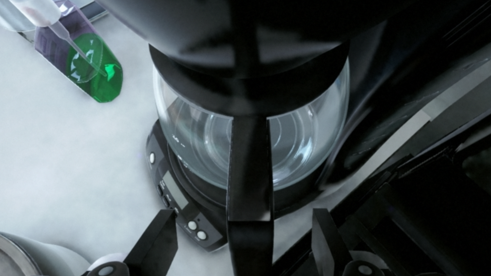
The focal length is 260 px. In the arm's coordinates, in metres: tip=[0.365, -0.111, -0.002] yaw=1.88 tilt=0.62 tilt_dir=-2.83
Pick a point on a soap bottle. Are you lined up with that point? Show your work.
Soap bottle: pixel (76, 44)
Going straight down, the gripper lands at: (250, 230)
Offset right in the image ≈ -0.176 m
Offset up in the image ≈ 0.178 m
Image right, in the arm's axes = (cos(yaw), sin(yaw)) = (cos(1.88), sin(1.88)) = (-0.304, 0.953)
Image up, in the arm's axes = (-sin(yaw), cos(yaw)) = (-0.953, -0.304)
Move = offset right × image right + offset up × image up = -0.176 × (-0.304, 0.953) + 0.178 × (-0.953, -0.304) = (-0.116, -0.222) m
Target = tip + move = (0.365, -0.111) + (-0.116, -0.222) = (0.249, -0.333) m
Length of the move = √((-0.116)² + (-0.222)²) = 0.250 m
Lined up (within 0.02 m)? 0.250 ≥ 0.02, so no
